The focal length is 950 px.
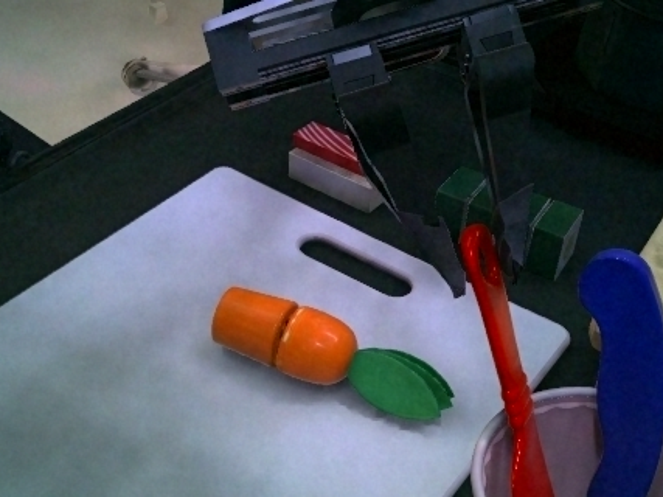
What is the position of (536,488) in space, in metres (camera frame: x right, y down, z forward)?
(0.078, 0.091, 0.362)

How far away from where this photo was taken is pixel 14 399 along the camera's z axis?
0.499 metres

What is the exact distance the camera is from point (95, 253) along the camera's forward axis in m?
0.598

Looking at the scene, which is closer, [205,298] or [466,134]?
[205,298]

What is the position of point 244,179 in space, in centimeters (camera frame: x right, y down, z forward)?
(-6.1, -4.9, 67.2)

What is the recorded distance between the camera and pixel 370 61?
1.104ft

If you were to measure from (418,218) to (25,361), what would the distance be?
28.1cm

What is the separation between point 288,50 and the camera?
340mm

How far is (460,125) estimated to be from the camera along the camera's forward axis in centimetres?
76.2

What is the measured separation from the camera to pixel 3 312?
0.551 metres

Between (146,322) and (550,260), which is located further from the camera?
(550,260)

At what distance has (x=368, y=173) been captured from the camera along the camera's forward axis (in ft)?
1.192

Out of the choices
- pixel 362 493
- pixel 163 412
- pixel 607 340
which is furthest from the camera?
pixel 163 412

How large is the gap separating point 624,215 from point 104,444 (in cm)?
39.6

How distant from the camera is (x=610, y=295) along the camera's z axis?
0.355m

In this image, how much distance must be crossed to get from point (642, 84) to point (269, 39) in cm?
44.9

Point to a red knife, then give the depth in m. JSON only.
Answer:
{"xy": [524, 427], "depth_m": 0.358}

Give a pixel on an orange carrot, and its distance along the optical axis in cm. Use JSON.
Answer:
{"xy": [312, 361], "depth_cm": 49.6}

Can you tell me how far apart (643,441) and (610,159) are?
406mm
